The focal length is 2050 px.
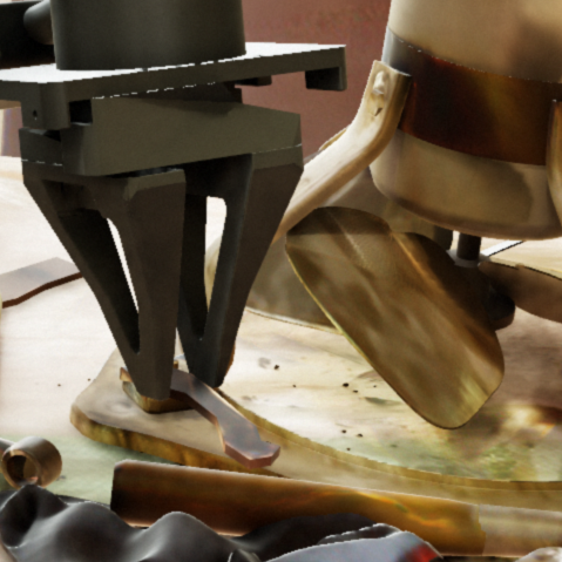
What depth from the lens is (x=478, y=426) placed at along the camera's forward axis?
85.7cm

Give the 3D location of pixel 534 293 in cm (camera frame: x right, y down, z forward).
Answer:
(10.8, 0.6, 87.5)

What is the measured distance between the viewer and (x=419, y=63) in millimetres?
811

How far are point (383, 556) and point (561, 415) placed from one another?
0.685 feet

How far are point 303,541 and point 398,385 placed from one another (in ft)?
0.30

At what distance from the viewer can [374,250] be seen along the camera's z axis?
83.9 centimetres

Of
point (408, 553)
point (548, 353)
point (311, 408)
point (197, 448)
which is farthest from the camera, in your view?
point (548, 353)

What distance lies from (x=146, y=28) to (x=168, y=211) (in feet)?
0.17

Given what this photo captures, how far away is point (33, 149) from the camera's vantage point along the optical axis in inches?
24.36

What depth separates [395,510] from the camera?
73.8 centimetres

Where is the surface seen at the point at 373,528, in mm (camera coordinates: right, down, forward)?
(32, 86, 716)

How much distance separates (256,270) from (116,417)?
0.686ft

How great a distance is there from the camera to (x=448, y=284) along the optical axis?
0.86 metres

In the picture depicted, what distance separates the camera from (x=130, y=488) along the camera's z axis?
732mm

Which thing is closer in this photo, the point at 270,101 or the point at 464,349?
the point at 464,349

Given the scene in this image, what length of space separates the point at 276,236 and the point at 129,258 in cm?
22.3

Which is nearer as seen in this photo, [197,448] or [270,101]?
[197,448]

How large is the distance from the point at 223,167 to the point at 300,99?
1.34m

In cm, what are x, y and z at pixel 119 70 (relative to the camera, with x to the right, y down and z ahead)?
(-4.6, -6.0, 58.3)

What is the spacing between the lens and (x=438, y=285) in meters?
0.85

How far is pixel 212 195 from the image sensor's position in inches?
24.28

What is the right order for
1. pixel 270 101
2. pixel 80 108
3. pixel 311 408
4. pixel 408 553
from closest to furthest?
pixel 80 108 < pixel 408 553 < pixel 311 408 < pixel 270 101

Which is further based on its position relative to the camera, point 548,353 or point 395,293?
point 548,353
